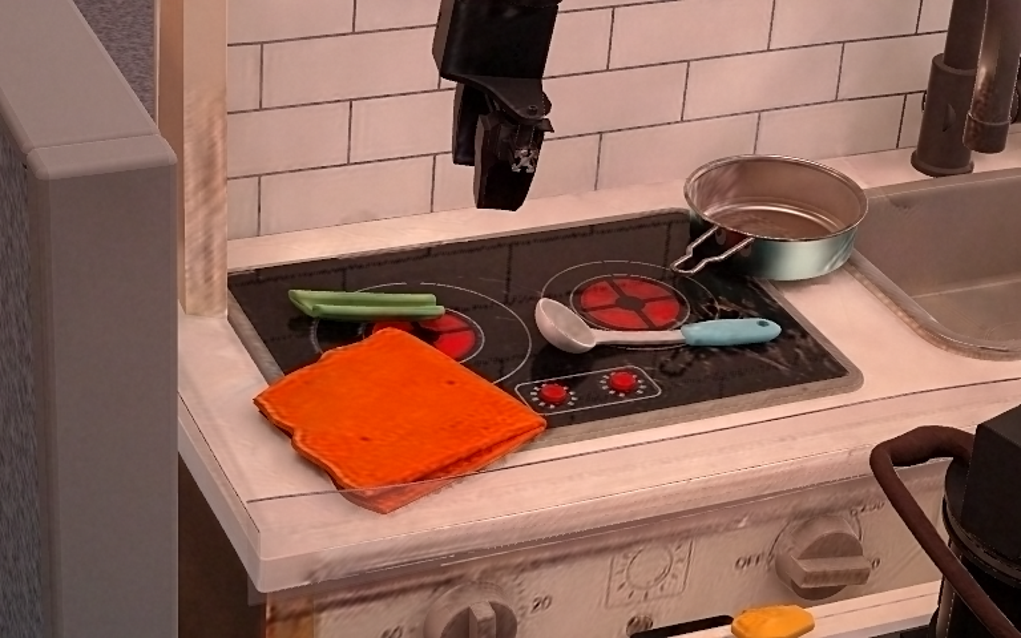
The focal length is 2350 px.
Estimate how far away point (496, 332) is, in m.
1.168
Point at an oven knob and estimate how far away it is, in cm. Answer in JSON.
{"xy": [827, 538], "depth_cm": 112.1}
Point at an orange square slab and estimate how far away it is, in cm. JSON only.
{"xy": [424, 399], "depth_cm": 109.6}
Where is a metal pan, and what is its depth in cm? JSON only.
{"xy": [774, 225], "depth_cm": 128.5}
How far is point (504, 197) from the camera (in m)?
1.094
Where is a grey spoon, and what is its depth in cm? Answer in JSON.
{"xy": [551, 322], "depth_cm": 113.8}
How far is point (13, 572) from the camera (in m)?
0.856
